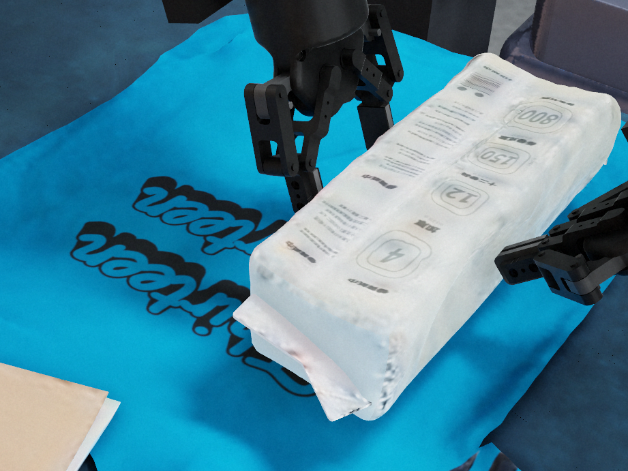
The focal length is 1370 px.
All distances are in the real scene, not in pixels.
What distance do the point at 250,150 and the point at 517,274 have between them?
0.923 ft

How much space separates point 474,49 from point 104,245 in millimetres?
627

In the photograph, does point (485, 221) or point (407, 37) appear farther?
point (407, 37)

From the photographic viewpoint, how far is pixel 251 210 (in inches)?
39.83

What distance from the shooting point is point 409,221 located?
841mm

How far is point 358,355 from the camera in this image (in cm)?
78.6

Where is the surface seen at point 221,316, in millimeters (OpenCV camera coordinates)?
(-62, 54, 920)

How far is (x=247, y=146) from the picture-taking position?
1073mm

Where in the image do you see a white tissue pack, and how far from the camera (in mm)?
(395,203), 851 mm

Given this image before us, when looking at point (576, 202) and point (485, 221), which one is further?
point (576, 202)

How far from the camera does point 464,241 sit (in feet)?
2.723

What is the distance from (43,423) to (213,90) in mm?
377

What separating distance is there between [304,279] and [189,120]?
0.320 metres

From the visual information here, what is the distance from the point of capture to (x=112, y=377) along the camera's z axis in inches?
34.08

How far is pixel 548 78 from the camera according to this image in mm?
1339

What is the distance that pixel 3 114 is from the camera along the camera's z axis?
3.582 ft

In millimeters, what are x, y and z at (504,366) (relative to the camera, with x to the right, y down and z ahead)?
(126, 86, 904)
